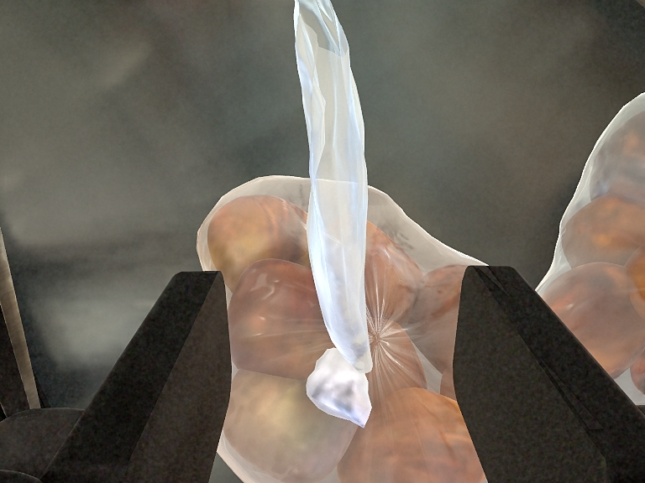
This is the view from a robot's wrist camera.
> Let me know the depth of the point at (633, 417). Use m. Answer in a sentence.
The distance between the lens and the point at (633, 417) is 0.039 m.
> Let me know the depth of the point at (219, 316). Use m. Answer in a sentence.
The distance between the lens and the point at (219, 316) is 0.068 m.
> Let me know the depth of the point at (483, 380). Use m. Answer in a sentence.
The distance between the lens and the point at (483, 380) is 0.062 m.
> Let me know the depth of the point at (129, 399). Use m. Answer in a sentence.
The distance between the lens and the point at (129, 399) is 0.042 m.
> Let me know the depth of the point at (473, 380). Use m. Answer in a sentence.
The distance between the lens and the point at (473, 380) is 0.066 m.
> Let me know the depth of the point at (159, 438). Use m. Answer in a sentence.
The distance between the lens and the point at (159, 438) is 0.043 m.
